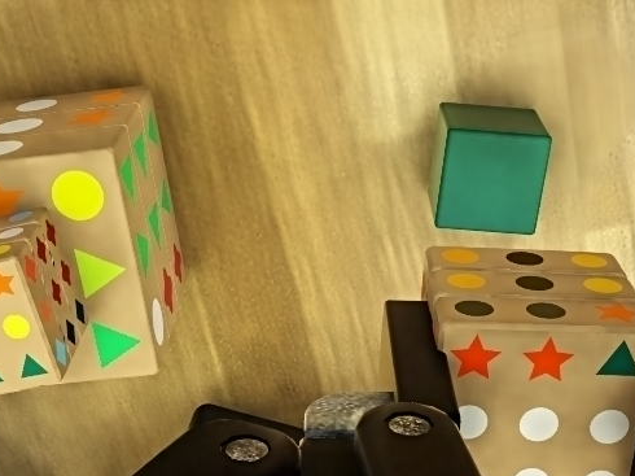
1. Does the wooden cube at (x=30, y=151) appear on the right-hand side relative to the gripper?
nope
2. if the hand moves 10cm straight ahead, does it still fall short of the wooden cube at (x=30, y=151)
nope
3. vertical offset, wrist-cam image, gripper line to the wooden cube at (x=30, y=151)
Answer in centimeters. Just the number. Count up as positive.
1
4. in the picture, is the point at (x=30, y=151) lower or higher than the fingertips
higher
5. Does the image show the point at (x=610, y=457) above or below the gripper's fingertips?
below
